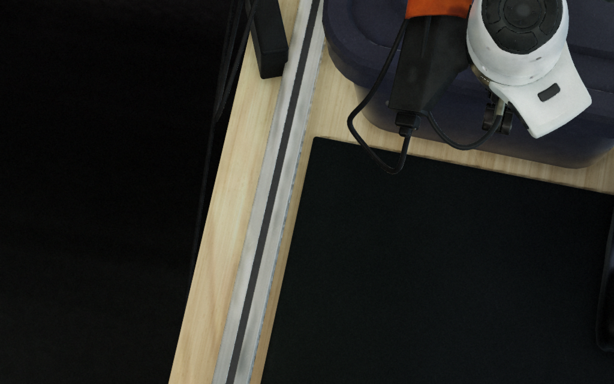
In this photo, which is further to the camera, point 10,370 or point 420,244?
point 10,370

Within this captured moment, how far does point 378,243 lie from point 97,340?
839 millimetres

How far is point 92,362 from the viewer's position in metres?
2.980

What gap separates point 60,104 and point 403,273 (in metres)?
1.026

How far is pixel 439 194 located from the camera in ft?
7.510

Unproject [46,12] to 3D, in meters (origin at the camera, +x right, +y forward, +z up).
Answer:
(-0.405, 3.185, 0.278)

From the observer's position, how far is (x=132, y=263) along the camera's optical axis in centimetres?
303.8

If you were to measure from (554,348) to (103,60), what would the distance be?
1162 mm

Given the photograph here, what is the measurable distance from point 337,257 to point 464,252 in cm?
14.1

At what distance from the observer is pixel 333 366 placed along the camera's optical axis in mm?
2208

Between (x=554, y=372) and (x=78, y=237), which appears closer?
(x=554, y=372)

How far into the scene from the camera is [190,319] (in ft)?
7.356

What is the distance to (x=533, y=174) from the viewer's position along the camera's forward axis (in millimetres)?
2320

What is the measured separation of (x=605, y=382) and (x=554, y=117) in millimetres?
451

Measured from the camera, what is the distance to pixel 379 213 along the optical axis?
2.278 meters

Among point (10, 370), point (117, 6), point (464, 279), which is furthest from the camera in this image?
point (117, 6)

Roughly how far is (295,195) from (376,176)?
9.3 cm

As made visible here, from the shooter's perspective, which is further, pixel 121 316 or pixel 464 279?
pixel 121 316

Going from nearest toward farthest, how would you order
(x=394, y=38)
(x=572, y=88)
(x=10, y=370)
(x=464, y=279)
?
(x=572, y=88) → (x=394, y=38) → (x=464, y=279) → (x=10, y=370)

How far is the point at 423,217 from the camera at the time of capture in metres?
2.278

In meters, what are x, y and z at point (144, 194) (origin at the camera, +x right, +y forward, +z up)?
(-0.245, 3.079, -0.004)

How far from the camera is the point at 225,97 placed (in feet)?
7.481

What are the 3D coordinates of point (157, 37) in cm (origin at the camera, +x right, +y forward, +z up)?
(-23.2, 317.6, 23.9)
